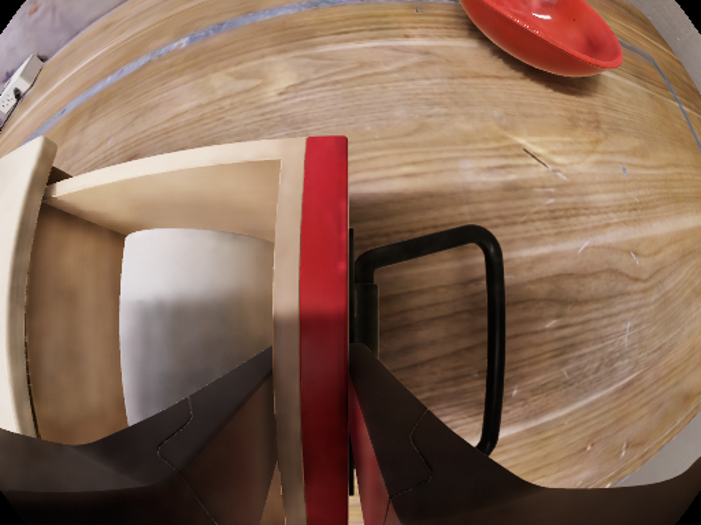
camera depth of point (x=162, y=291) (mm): 72
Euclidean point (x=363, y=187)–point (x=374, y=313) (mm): 87
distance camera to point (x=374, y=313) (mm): 94
